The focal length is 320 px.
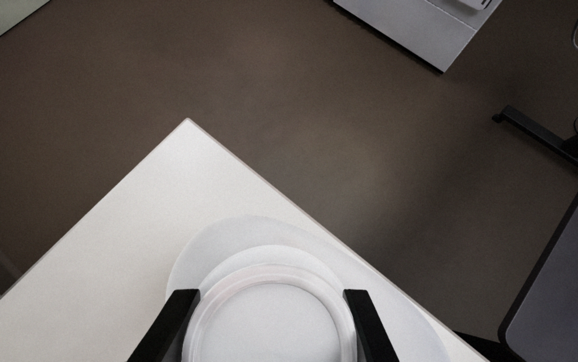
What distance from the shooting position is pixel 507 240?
1349 mm

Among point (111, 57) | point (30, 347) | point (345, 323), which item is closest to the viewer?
point (345, 323)

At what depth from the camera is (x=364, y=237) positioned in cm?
134.3

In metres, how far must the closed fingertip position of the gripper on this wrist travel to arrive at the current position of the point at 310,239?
0.060

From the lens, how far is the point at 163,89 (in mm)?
1552

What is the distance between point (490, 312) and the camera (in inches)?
49.60

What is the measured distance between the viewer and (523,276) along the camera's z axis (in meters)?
1.303

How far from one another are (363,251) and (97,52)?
1626 mm

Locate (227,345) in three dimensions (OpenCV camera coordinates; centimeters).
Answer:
(-1.5, 3.9, 7.5)

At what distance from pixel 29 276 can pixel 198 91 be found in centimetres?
128.3

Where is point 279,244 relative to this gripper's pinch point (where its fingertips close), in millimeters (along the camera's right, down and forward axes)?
(1, -14, 40)

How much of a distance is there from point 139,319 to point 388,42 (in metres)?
1.703

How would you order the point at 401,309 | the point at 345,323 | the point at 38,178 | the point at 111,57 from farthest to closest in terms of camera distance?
the point at 111,57 → the point at 38,178 → the point at 401,309 → the point at 345,323

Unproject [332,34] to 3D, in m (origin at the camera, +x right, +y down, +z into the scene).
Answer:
(0.231, -0.774, 1.668)

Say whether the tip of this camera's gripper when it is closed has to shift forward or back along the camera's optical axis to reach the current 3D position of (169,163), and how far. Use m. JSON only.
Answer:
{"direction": "forward", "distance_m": 0.357}

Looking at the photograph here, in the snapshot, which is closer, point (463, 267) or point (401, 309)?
point (401, 309)

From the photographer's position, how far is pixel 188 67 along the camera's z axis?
1593mm

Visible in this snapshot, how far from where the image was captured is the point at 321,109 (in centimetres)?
153.0

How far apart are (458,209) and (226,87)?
1.214m

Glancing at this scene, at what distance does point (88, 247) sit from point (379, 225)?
1152mm

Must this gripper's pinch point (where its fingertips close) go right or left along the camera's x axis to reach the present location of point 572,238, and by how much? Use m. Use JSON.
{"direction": "right", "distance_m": 0.447}

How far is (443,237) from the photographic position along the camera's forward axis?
134.9 cm

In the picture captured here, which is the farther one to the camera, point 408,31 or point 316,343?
point 408,31

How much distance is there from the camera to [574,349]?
1.453 ft

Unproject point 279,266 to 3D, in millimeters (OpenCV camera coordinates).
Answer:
(-2, 22, 80)

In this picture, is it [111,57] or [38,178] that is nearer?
[38,178]

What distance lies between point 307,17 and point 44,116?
1398 millimetres
